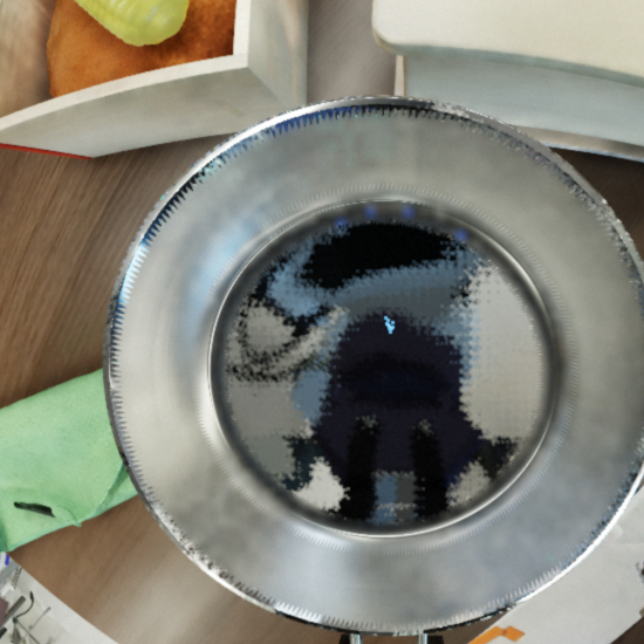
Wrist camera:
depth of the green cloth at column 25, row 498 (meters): 0.279
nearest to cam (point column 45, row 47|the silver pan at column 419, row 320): silver pan at column 419, row 320
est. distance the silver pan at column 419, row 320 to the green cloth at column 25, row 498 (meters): 0.314
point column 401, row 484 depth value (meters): 0.127
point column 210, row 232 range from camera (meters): 0.111
